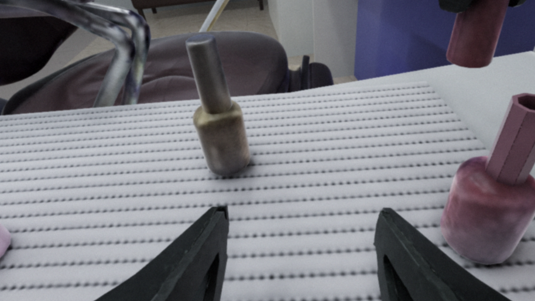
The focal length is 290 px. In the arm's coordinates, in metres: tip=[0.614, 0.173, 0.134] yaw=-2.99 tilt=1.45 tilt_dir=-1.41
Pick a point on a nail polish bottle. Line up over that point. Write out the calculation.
Nail polish bottle: at (226, 137)
Spot straight below the gripper: (305, 278)
Error right in the image ≈ -0.040 m
Error up in the image ≈ 0.058 m
Image right, in the arm's axes = (cos(yaw), sin(yaw)) = (cos(-2.99), sin(-2.99)) = (-0.989, -0.151)
Image up, in the arm's axes = (-sin(yaw), cos(yaw)) = (0.151, -0.989)
Move = error right × image right + error up × image up = -0.040 × (-0.989, -0.151) + 0.058 × (0.151, -0.989) = (0.048, -0.051) m
Goal = tip + move = (0.614, 0.173) + (0.048, -0.051) = (0.662, 0.122) m
Distance to move = √(0.048² + (-0.051)²) = 0.070 m
Already lined up (within 0.02 m)? 0.070 ≥ 0.02, so no
